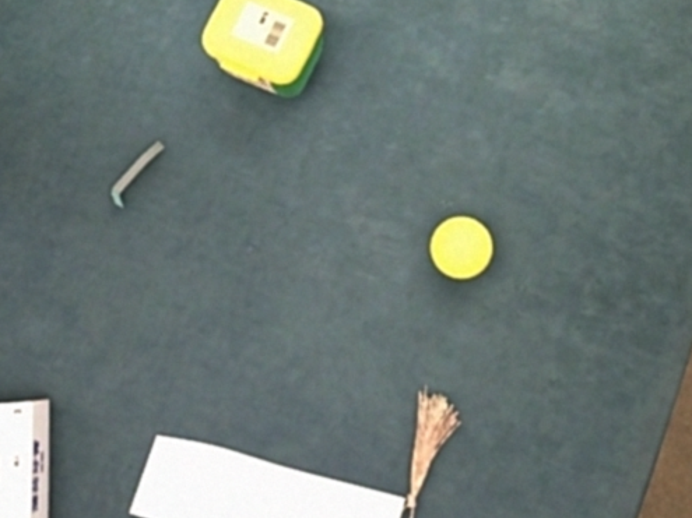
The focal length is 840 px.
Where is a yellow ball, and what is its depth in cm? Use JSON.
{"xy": [470, 256], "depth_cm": 67.3}
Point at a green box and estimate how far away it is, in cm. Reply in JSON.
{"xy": [250, 17], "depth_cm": 71.2}
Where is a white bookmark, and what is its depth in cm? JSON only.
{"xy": [319, 514], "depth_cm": 67.1}
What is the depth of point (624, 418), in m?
0.682
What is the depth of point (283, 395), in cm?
69.8
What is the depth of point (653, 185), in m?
0.730
